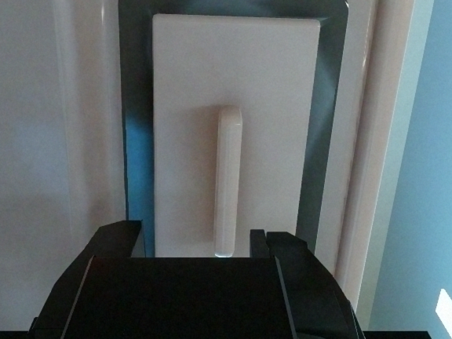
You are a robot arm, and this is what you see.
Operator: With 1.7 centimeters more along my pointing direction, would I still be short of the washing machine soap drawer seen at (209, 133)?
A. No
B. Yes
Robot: B
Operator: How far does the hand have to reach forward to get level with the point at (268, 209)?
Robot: 28 millimeters
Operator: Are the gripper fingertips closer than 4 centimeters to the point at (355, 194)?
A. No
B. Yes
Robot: A
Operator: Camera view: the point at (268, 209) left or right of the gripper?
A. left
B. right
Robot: B
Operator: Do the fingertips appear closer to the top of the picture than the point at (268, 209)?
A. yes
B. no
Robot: B
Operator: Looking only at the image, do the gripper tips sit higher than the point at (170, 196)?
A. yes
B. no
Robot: B
